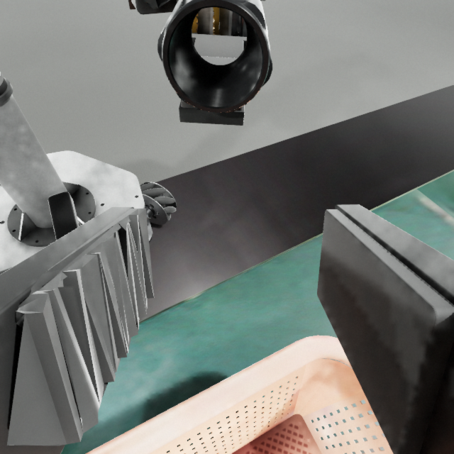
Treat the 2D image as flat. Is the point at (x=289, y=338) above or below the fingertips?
below

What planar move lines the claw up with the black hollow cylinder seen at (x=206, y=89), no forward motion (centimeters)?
left 1.2 centimetres, up 5.0 centimetres

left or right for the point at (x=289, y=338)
right

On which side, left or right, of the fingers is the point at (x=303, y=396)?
right

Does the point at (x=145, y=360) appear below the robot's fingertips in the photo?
yes

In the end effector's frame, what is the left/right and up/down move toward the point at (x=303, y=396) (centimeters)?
right 5.1 centimetres, down 14.7 centimetres

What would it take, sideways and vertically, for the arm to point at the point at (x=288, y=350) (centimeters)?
right 3.3 centimetres, down 9.1 centimetres

